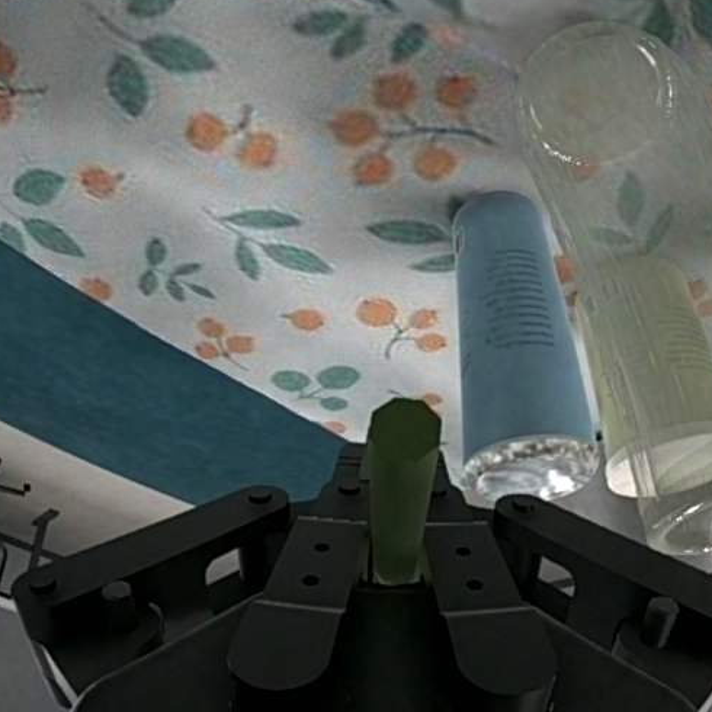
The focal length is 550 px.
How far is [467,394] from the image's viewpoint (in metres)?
0.22

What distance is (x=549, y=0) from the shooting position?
7.31 inches

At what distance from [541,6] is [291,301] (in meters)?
0.23

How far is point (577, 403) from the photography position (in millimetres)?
198

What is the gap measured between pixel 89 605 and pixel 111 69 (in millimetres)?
242

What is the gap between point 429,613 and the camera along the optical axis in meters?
0.08

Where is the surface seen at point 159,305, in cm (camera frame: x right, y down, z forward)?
(-13.7, -3.4, 36.6)

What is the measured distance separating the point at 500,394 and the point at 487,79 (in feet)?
0.46

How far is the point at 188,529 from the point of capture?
0.10m

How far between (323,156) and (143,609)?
9.10 inches

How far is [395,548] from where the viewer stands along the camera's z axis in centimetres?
7.8

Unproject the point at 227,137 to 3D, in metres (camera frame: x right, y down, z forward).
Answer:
(-0.066, -0.109, 0.256)

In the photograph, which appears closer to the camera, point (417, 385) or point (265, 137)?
point (265, 137)

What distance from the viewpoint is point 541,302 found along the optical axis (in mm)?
225

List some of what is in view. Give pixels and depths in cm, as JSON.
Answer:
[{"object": "clear glass vase", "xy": [632, 116], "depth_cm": 14.6}]

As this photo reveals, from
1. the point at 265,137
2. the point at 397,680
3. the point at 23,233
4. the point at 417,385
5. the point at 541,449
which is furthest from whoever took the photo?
the point at 417,385

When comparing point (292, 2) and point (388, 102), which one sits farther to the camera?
point (388, 102)

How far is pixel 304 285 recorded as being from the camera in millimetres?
342
